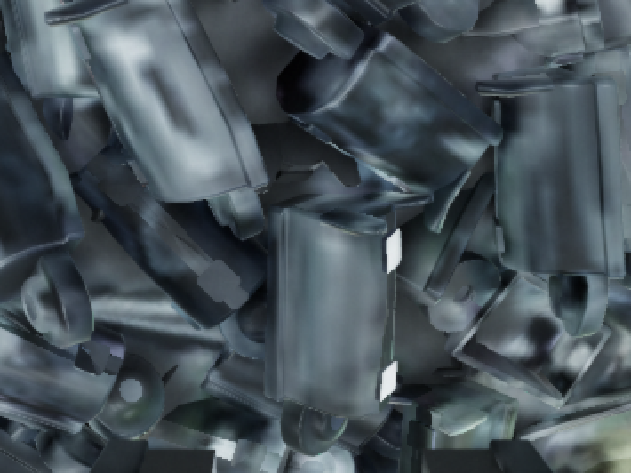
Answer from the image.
> What's the camera depth reading for the surface at (288,141)? Say it as you would aloud.
One hundred twenty-eight millimetres
> Tell me how far it is between the surface at (180,73) and the surface at (205,372). Say it as you would aloud.
Fifty-five millimetres
> Tell me the distance from the camera to the surface at (434,153). Say it as you would aloud.
One hundred twenty-nine millimetres
> How far apart, point to point, are the surface at (434,153) and the surface at (288,141)? Say it as you would aloud.
Eighteen millimetres
> How far is the surface at (180,73) from me, looking through this camera? Say it as you would aloud.
One hundred fourteen millimetres
